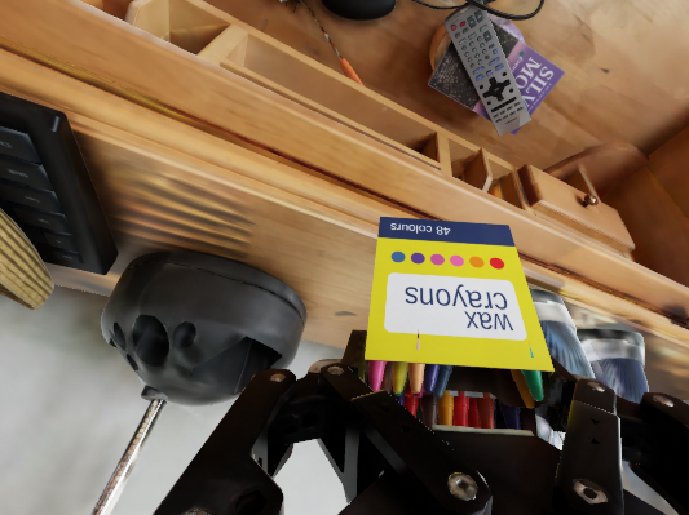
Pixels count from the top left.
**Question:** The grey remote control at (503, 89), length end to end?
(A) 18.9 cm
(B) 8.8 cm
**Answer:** A

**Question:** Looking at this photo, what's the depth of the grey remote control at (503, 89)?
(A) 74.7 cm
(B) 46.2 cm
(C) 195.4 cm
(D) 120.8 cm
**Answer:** B

